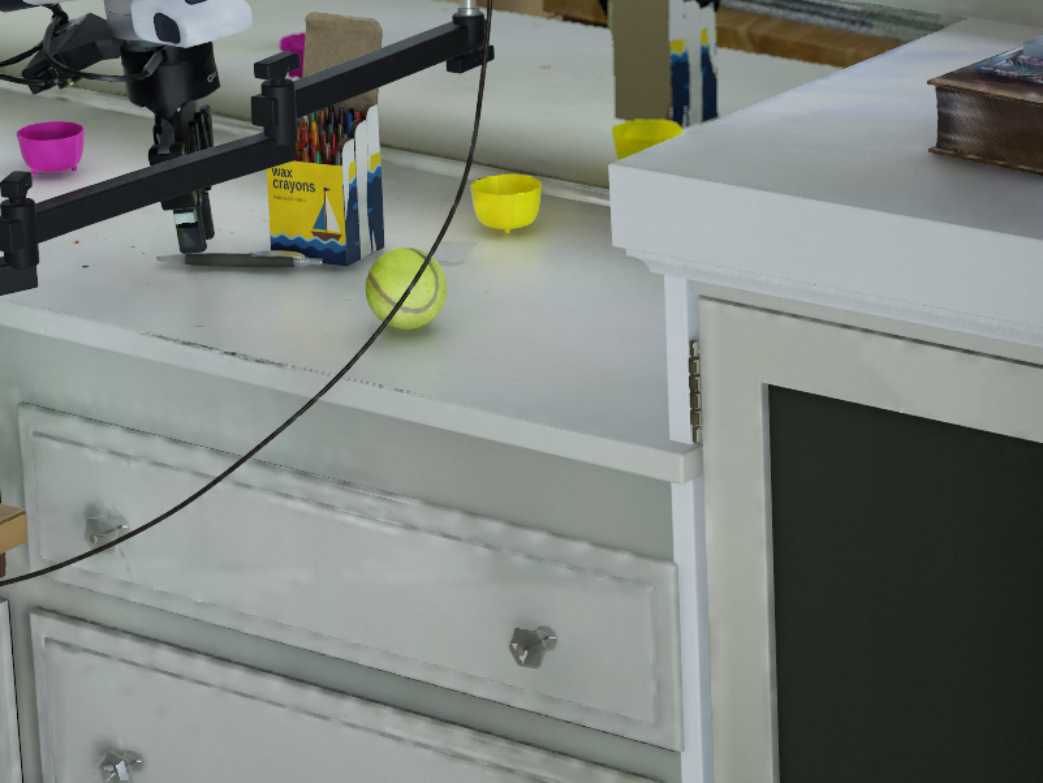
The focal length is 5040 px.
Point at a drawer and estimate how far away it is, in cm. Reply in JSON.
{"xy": [328, 560], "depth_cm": 386.3}
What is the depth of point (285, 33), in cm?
435.5
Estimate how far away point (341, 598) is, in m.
3.865
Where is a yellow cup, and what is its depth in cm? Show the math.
Pixel: (496, 210)
Opposite edges: (472, 203), (539, 203)
Apparent size = 539 − 472 = 67 px
Actual size ≈ 5.4 cm
Distance from the camera = focal length × actual size ÷ apparent size = 5040 × 5.4 ÷ 67 = 406.2 cm
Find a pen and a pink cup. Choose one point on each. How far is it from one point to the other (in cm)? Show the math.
Pen: at (194, 259), depth ≈ 405.3 cm
Pink cup: at (37, 149), depth ≈ 430.5 cm
Offset across the image ≈ 17.3 cm
Depth offset = 430.5 − 405.3 = 25.2 cm
Distance = √(offset across the image² + depth offset²) = √(17.3² + 25.2²) = 30.6 cm
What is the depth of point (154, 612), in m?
4.023
